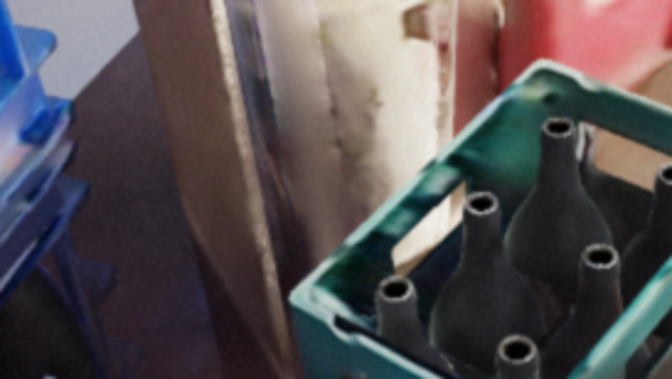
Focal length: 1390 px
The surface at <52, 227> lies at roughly 99.0 cm from the camera.
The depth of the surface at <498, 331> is 104.0 cm.
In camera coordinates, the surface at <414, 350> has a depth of 96.9 cm.
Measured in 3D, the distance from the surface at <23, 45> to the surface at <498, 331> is 39.8 cm.
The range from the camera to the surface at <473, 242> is 101.1 cm.
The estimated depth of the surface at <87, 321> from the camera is 105.6 cm.
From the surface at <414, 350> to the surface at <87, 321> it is 25.6 cm.
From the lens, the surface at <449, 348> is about 106.1 cm away.
